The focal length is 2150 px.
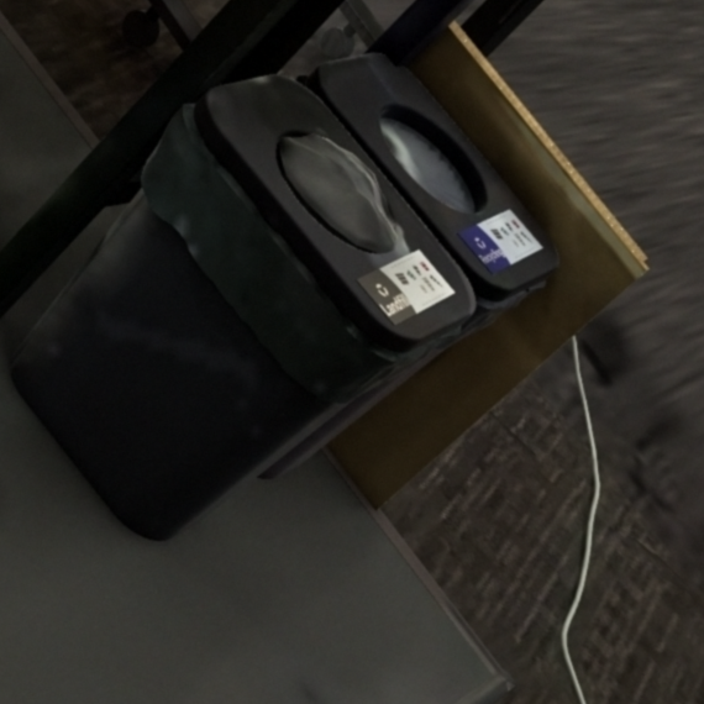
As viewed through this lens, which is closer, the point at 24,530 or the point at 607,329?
the point at 24,530

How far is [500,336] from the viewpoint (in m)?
3.19

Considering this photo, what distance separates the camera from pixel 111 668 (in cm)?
269.3

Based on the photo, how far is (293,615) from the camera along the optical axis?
9.925ft

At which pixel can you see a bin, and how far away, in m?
(192, 387), 2.781 m

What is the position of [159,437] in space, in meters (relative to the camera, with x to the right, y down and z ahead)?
(-0.253, 0.113, 2.826)

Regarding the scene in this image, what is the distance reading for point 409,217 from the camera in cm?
285.9

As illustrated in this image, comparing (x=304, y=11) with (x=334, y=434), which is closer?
(x=334, y=434)

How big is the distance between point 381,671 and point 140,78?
121.0cm

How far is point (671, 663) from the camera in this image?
12.053 ft

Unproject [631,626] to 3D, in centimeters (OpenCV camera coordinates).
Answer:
(47.7, 46.8, 366.4)

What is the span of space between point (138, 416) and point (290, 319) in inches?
11.61

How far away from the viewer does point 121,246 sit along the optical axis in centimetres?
278.6

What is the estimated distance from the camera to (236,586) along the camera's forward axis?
9.776 ft

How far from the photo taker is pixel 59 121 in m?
3.46

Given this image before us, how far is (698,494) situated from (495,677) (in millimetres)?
1040

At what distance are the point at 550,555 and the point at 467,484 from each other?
0.19m

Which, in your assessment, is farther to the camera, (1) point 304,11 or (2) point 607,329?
(2) point 607,329
